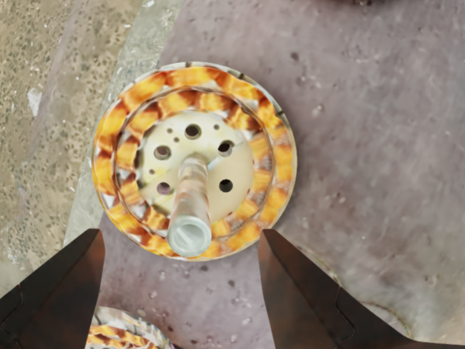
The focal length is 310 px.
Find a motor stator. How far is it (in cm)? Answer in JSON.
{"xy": [162, 228], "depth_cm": 18.8}
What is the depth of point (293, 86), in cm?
17.9
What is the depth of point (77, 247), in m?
0.08
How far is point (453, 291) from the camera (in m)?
0.18
